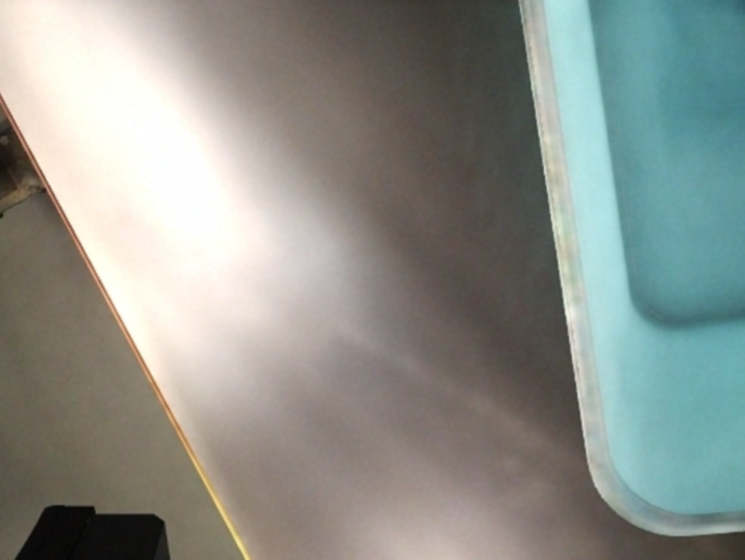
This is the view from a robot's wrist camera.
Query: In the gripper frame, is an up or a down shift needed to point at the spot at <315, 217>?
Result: In the end effector's frame, pointing straight at the spot at <315, 217> requires the gripper to move down.
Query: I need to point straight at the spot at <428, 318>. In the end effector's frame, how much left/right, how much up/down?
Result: Aligning the claw with the spot at <428, 318> in the gripper's frame takes 0.2 centimetres right and 5.9 centimetres down.
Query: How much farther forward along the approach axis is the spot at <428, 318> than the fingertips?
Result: Looks like 13.9 centimetres.
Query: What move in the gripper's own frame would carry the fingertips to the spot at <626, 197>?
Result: In the end effector's frame, the offset from the fingertips to the spot at <626, 197> is 5.1 centimetres right, 2.2 centimetres down and 13.7 centimetres forward.
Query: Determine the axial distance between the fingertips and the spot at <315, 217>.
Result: 15.4 centimetres ahead.
